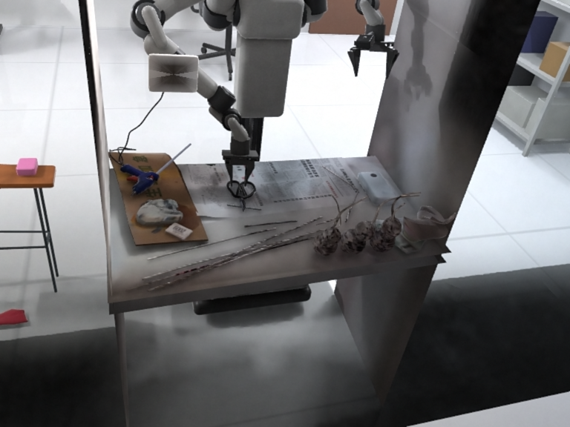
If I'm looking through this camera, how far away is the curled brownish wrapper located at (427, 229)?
1.38 metres
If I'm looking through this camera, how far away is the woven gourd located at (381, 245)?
1.36 metres
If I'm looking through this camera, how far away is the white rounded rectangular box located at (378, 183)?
1.63 metres
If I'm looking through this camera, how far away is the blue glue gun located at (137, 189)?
1.42 metres
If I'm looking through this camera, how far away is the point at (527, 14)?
1.08 metres
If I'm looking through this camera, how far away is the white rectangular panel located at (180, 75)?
1.17 metres
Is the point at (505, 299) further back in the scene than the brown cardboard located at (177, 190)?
yes
